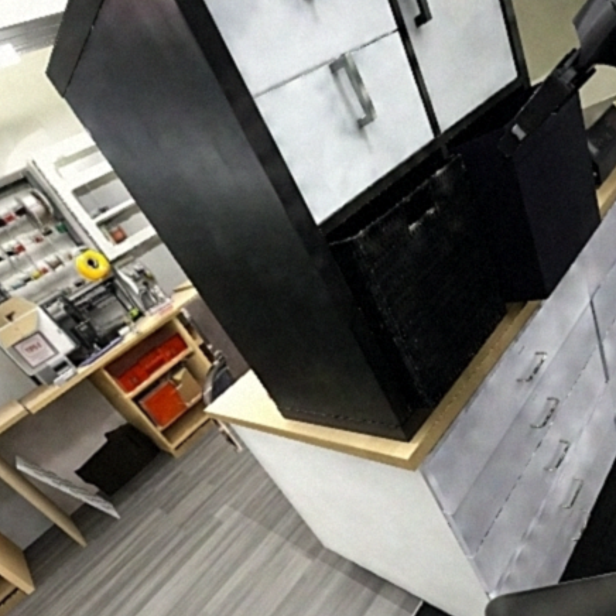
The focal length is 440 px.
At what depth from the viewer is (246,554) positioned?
1892 mm

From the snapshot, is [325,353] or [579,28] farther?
[325,353]

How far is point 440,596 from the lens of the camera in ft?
3.462

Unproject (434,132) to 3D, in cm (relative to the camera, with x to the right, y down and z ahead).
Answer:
(22.6, -29.2, 82.8)

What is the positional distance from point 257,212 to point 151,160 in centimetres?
22.8

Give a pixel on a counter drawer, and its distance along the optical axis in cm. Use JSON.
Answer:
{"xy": [544, 396], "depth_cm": 100.1}

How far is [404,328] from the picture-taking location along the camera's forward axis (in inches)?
26.99

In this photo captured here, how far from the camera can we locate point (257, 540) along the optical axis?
1.941 meters

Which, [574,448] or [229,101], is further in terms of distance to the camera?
[574,448]

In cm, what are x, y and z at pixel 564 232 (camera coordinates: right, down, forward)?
(52.6, -14.3, 90.5)

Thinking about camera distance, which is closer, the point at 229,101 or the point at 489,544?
the point at 229,101

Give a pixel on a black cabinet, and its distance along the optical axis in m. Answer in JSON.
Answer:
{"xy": [274, 14], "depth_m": 0.640}

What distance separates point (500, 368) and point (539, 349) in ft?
0.566

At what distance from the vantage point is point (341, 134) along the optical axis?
0.693 metres

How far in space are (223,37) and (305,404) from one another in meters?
0.617

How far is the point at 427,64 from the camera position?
2.715 feet

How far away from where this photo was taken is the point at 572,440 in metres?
1.097

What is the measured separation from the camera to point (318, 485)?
117.3 centimetres

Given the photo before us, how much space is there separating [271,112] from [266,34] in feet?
0.293
